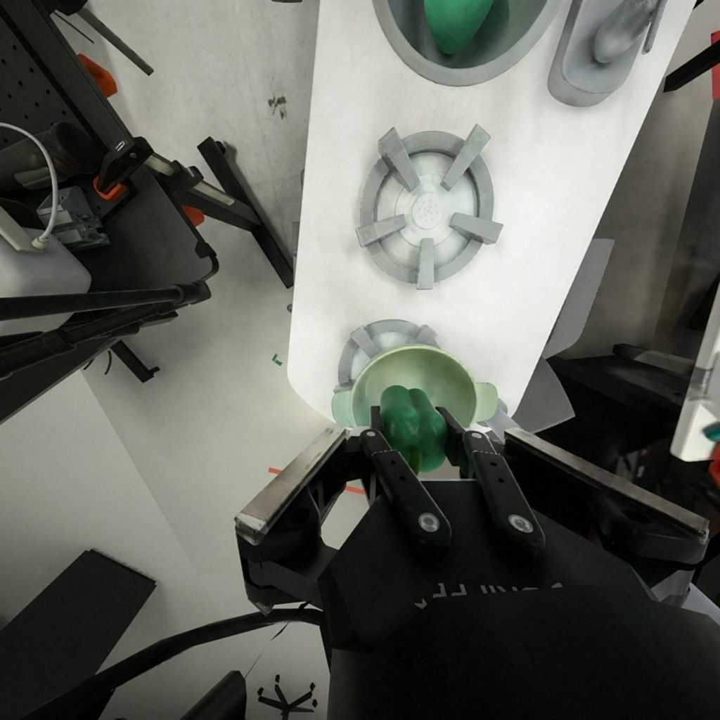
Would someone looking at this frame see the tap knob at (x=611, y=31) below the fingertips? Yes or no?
No.
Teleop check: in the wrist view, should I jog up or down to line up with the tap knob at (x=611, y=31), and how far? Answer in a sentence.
Shift 10.8 inches up to line up.
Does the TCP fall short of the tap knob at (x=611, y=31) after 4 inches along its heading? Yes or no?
no
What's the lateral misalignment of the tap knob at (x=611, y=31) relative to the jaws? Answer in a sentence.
I'd say 5.9 inches right.
